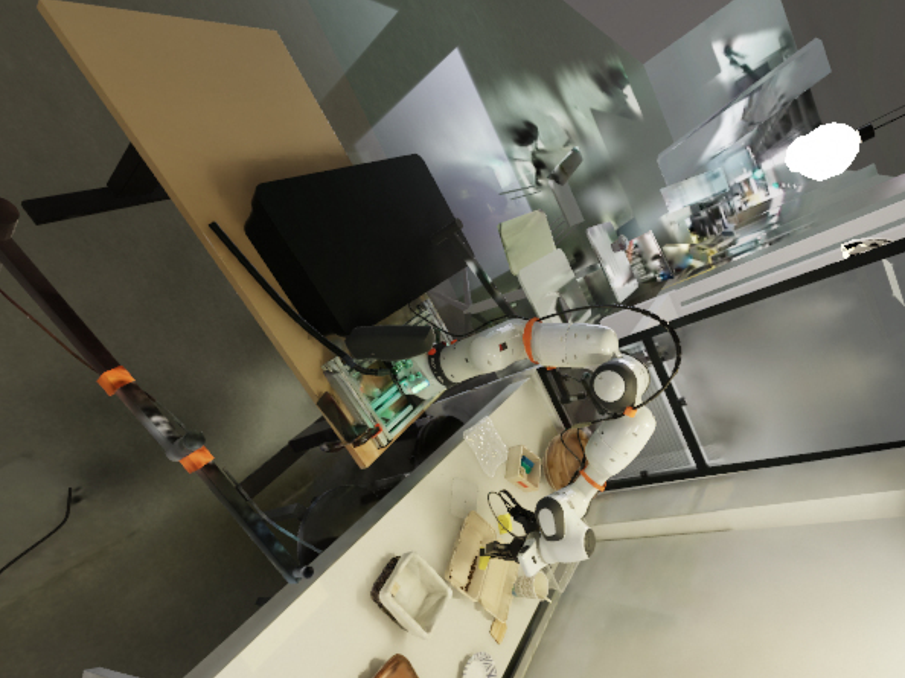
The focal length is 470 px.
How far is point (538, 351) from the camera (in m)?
1.151
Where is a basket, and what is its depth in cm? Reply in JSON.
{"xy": [406, 607], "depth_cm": 123.4}
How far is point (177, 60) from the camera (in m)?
1.153
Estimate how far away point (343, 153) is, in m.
1.520
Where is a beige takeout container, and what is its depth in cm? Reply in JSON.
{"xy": [483, 582], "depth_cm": 143.2}
